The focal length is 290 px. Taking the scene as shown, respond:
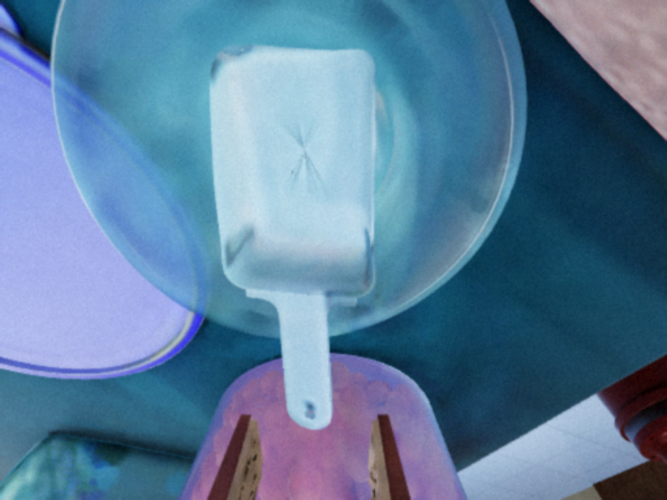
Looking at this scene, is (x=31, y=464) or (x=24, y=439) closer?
(x=31, y=464)

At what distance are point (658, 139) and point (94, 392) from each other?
0.374m

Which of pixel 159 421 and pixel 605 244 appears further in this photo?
pixel 159 421

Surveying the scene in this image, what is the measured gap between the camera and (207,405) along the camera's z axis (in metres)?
0.233

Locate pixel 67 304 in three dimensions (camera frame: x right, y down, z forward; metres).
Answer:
(-0.156, 0.032, 0.169)

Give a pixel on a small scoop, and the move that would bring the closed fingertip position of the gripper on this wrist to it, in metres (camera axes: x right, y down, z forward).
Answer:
[305, 156], offset (-0.005, -0.101, 0.013)

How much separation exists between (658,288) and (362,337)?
17.6 cm

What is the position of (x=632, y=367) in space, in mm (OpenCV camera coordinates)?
(216, 85, 209)

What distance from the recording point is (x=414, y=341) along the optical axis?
0.635 feet

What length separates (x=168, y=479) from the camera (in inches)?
9.96

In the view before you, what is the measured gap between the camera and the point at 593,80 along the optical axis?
0.113m

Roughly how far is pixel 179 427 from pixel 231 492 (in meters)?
0.226

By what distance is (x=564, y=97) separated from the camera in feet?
0.382

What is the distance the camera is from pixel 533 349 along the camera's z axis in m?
0.198

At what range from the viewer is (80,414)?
0.240 meters

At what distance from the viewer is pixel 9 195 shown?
0.438 ft

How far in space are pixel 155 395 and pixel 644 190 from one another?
1.086ft

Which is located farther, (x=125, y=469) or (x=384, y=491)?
(x=125, y=469)
